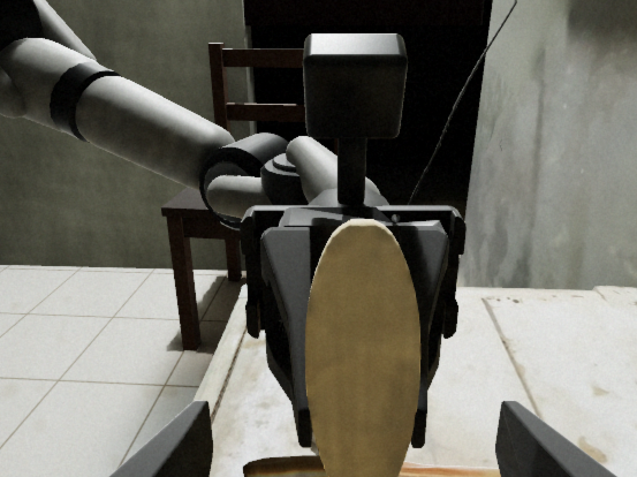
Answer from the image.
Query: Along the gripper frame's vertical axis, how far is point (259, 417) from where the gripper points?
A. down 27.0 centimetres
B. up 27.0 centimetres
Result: A. down 27.0 centimetres
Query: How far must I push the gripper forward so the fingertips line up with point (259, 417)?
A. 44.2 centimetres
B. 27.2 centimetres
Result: B. 27.2 centimetres
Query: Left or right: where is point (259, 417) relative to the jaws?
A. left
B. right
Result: A. left
